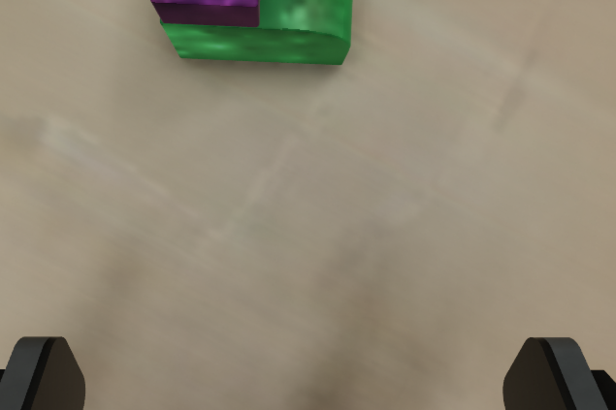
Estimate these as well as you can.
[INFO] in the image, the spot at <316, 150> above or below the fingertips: above
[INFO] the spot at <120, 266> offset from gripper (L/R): 64 millimeters to the left
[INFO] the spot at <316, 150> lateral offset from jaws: 12 millimeters to the right
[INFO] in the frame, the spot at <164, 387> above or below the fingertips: below
